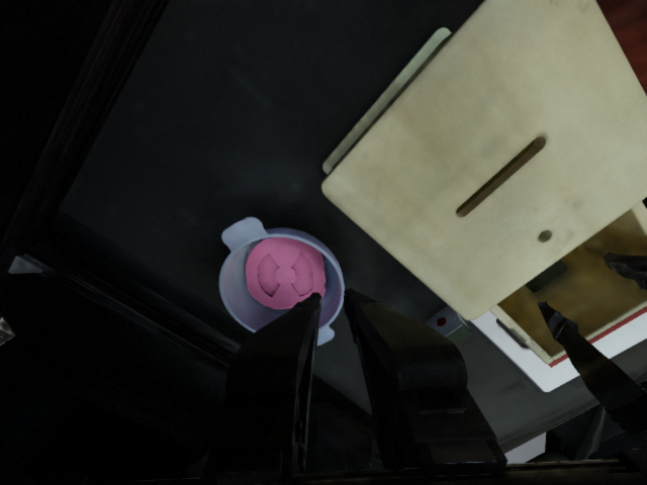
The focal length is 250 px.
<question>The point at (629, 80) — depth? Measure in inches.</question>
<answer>5.0</answer>
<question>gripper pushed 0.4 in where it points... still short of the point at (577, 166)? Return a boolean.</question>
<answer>true</answer>
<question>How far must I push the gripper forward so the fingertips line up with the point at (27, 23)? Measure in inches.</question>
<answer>3.1</answer>
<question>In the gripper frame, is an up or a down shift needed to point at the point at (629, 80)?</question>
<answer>up</answer>
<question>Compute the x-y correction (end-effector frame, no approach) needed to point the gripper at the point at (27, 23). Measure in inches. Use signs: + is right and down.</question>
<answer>(-7.5, -6.0)</answer>
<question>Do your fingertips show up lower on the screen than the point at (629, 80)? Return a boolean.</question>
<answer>true</answer>
